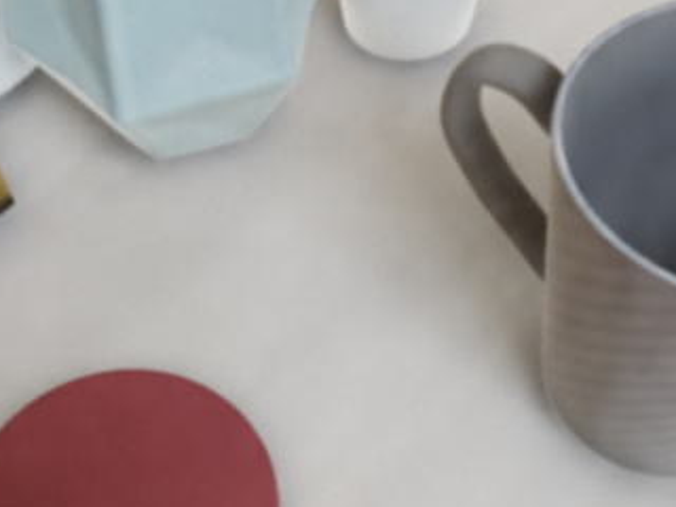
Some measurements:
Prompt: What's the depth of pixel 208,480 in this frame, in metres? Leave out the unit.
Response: 0.315

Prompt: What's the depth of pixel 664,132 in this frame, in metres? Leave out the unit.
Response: 0.305

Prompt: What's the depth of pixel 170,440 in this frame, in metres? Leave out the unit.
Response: 0.323

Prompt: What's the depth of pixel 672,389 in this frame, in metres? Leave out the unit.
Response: 0.267

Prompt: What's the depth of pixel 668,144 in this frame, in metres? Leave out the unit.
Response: 0.309

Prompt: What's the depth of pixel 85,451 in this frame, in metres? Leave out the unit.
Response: 0.321

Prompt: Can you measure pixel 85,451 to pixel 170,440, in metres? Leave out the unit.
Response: 0.024

